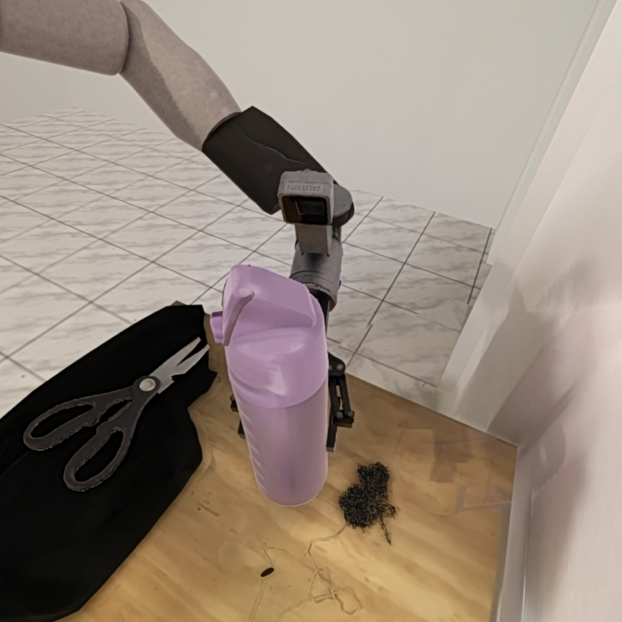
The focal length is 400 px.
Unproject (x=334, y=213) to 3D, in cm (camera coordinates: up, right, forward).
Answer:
(11.3, 2.7, 45.4)

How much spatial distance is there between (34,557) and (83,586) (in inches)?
1.83

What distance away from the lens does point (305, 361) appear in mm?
238

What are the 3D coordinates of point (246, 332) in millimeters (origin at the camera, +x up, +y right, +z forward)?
(-12, -38, 230)

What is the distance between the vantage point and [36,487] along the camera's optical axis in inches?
14.84

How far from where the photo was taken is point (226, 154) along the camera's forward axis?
0.468m

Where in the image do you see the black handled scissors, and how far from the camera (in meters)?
(136,392), 0.448 meters

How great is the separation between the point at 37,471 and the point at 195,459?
0.485 ft

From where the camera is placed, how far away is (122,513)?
37.7 centimetres

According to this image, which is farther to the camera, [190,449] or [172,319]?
[172,319]

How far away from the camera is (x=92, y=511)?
36.8cm

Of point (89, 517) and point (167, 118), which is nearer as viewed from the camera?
point (89, 517)

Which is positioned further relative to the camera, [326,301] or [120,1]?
[120,1]

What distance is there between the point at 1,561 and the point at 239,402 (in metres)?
0.246

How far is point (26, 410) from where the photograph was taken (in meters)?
0.443

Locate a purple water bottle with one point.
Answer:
(291, 462)

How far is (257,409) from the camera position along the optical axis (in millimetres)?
263

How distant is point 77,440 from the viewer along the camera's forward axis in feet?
1.346

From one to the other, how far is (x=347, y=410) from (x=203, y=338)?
272 millimetres
